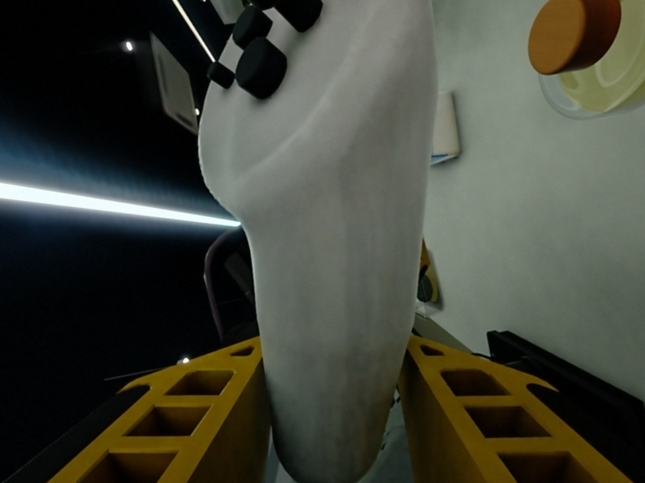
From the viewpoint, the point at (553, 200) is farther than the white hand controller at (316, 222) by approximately 233 mm.
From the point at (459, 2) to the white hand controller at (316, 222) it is 485 mm.
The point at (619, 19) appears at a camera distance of 168 mm.
